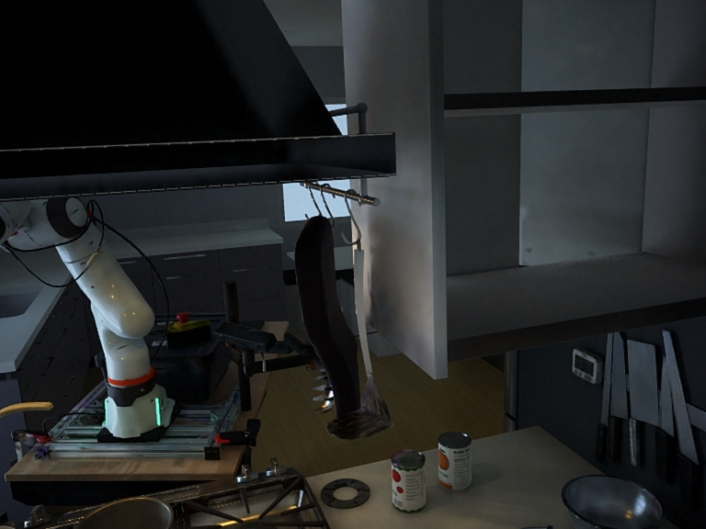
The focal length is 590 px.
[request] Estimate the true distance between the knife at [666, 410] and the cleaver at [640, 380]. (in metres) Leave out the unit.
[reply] 0.08
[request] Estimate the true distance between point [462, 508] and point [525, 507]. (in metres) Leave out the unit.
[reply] 0.14
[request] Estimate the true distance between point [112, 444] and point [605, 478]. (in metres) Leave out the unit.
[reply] 1.23
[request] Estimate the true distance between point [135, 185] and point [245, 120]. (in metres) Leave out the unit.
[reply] 0.35
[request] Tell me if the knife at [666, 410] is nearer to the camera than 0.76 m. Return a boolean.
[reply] False
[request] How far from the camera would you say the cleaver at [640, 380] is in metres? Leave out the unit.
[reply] 1.25
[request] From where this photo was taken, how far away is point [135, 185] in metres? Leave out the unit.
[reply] 0.68
